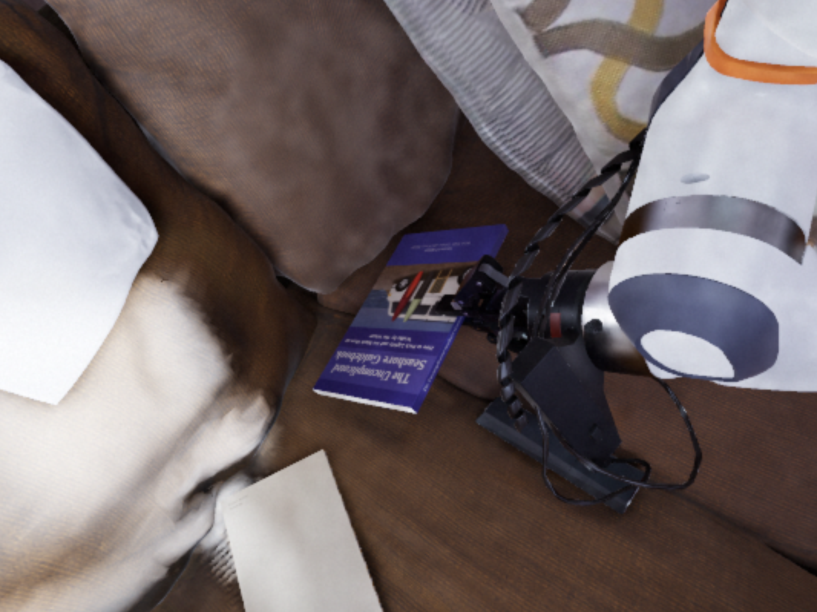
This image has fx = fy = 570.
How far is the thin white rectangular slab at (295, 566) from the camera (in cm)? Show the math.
Actual span: about 12.4 cm
Edge pixels: (240, 587), (358, 544)
Span in pixels = sqrt((358 - 240)^2 + (587 - 544)^2) = 126 px
Distance from the camera = focal length * actual span / span in pixels = 570 * 12.4 / 126 = 56.1 cm
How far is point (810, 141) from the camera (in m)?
0.293
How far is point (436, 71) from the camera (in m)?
0.610
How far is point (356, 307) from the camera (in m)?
0.730
